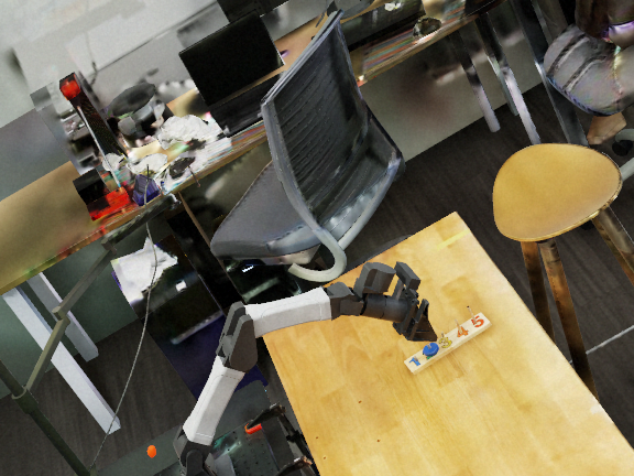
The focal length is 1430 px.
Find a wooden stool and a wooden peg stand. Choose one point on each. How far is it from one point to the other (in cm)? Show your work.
Wooden stool: at (523, 211), depth ≈ 355.0 cm
Wooden peg stand: at (467, 334), depth ≈ 331.5 cm
Offset across the image ≈ 34.7 cm
Depth offset = 355.0 − 331.5 = 23.5 cm
Straight-line distance = √(offset across the image² + depth offset²) = √(34.7² + 23.5²) = 41.9 cm
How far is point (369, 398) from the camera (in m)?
3.319
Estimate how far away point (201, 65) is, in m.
4.893
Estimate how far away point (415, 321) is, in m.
3.212
